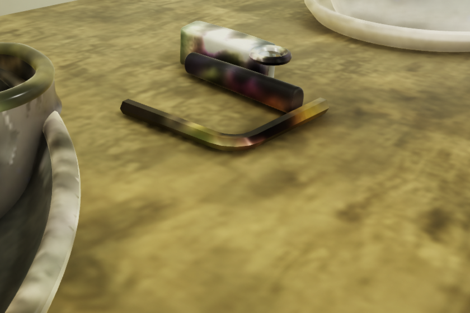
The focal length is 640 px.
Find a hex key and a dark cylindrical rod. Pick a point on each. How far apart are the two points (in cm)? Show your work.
Hex key: at (248, 140), depth ≈ 25.5 cm
Dark cylindrical rod: at (248, 80), depth ≈ 30.2 cm
Difference across the image ≈ 2.8 cm
Depth difference = 30.2 − 25.5 = 4.7 cm
Total distance = √(difference across the image² + depth difference²) = √(2.8² + 4.7²) = 5.5 cm
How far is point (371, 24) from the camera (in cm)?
39.2
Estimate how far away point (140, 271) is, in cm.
18.5
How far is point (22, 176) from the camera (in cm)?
17.3
